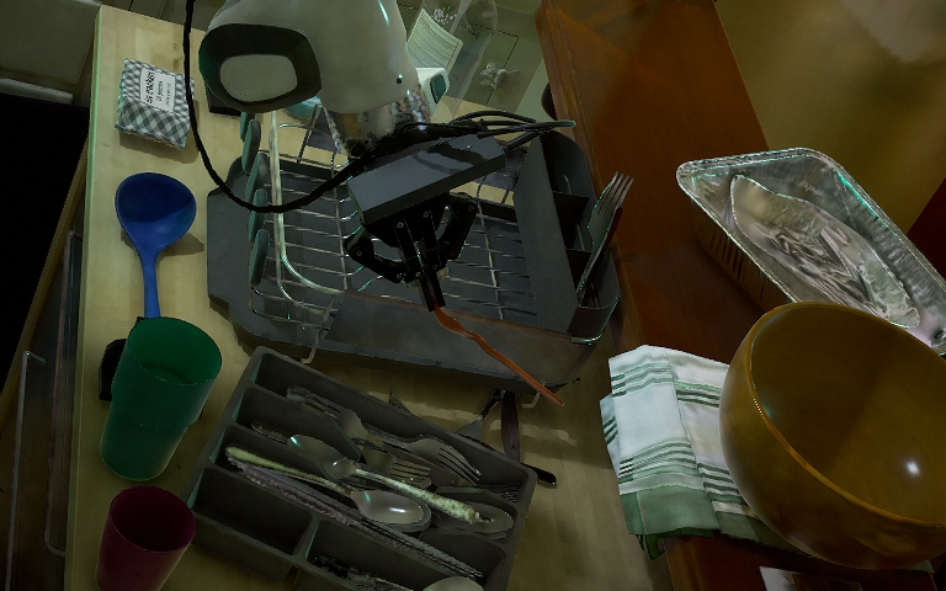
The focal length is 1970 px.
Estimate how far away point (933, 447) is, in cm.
192.6
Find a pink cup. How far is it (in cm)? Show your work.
Position in the image: (152, 512)
Edge pixels: (103, 532), (184, 552)
Size in the image = √((184 − 103)² + (552 − 532)²) = 83 px
True size ≈ 7.0 cm
Depth = focal length × true size / size in the image = 1970 × 7.0 / 83 = 166.1 cm
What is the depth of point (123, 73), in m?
2.21
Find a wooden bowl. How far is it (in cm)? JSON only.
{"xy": [860, 456], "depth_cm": 194.2}
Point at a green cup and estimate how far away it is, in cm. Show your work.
Position in the image: (152, 365)
Edge pixels: (124, 477), (186, 321)
Size in the image = √((186 − 124)² + (477 − 321)²) = 168 px
True size ≈ 15.5 cm
Depth = focal length × true size / size in the image = 1970 × 15.5 / 168 = 181.8 cm
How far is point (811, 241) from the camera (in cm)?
225.9
